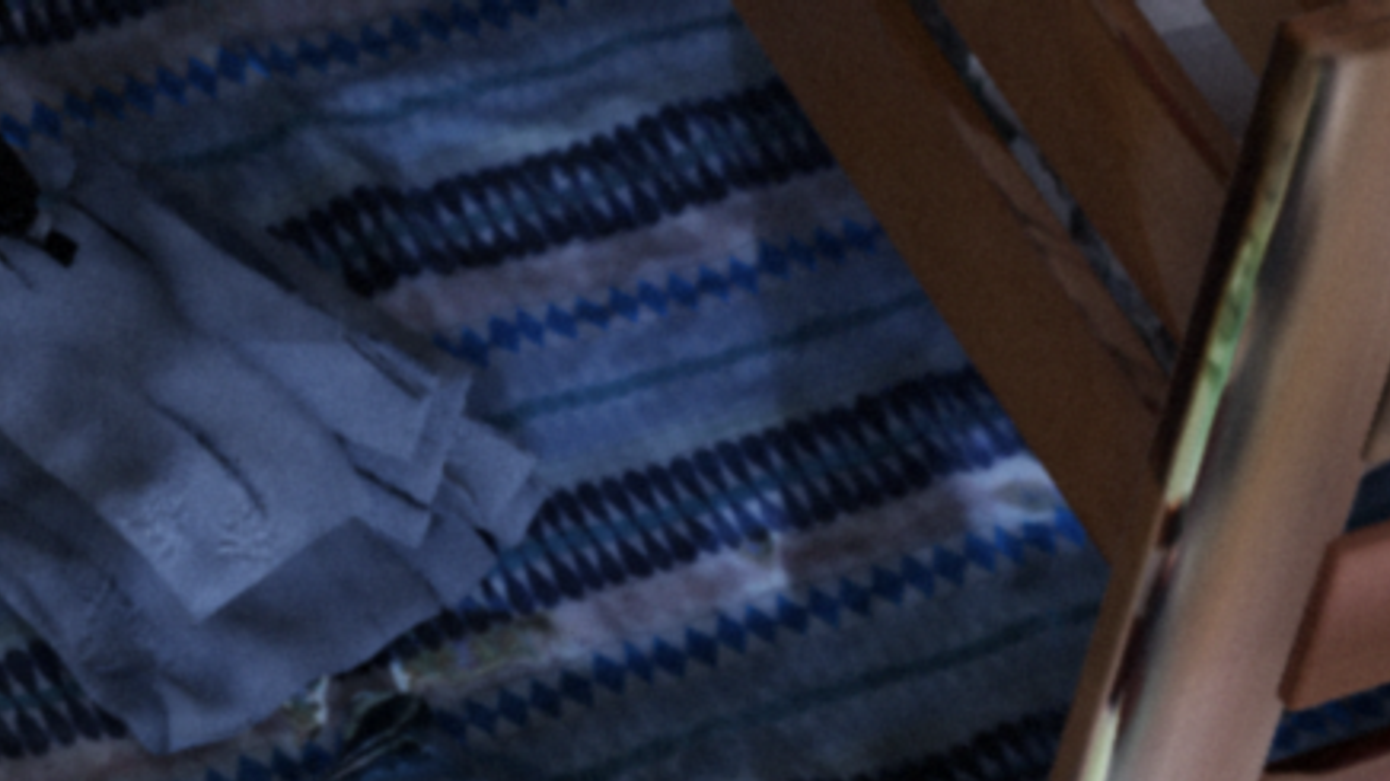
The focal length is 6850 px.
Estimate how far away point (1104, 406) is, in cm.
386.9
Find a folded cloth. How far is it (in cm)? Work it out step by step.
Location: (329, 511)
Opposite edges: (52, 647), (334, 280)
Apparent size = sqrt((334 - 52)**2 + (647 - 280)**2) = 463 px
True size ~ 32.4 cm
Depth = focal length * true size / apparent size = 6850 * 32.4 / 463 = 479.4 cm
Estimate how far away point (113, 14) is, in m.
5.077
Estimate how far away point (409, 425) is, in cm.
457.1
